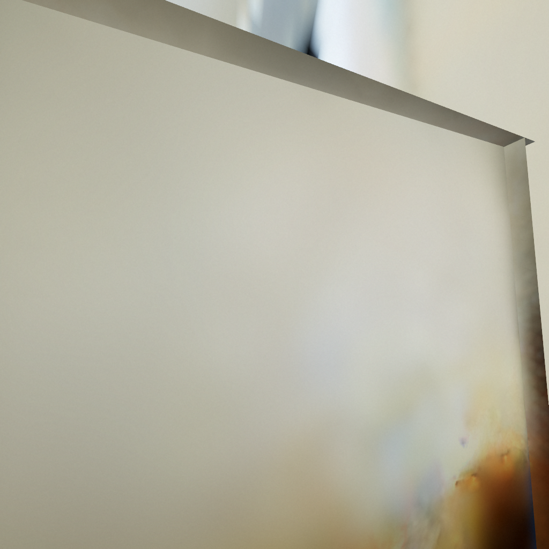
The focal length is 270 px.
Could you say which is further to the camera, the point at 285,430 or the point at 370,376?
the point at 370,376

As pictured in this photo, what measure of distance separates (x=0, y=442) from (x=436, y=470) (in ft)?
5.40

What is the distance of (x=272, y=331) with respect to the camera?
3.440 feet

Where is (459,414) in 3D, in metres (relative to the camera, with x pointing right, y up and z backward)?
(0.913, -0.688, -1.345)

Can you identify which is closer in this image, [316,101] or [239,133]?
[239,133]

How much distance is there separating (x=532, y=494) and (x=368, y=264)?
5.206 feet

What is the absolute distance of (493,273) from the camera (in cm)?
152.8

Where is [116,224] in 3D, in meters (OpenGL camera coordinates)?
(-0.518, 0.163, -0.896)

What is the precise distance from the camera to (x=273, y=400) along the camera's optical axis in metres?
1.03

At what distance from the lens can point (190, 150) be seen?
1.00 metres

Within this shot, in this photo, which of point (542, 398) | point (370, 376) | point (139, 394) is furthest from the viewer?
point (542, 398)

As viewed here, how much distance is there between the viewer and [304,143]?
117.4 centimetres

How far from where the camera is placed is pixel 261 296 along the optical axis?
3.435ft

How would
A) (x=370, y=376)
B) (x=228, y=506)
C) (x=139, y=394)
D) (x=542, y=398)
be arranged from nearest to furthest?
(x=139, y=394) → (x=228, y=506) → (x=370, y=376) → (x=542, y=398)

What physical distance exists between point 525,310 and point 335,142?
1.42m

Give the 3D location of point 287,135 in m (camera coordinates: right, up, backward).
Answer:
(0.053, 0.585, -1.149)

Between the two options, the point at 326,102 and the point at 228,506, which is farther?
the point at 326,102

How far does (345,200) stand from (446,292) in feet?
2.36

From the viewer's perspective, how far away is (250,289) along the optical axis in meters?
1.03

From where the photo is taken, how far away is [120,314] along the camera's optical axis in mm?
878

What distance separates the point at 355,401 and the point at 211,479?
61.7cm

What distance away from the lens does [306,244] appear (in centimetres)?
113.5

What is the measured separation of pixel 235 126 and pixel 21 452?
125.0 cm
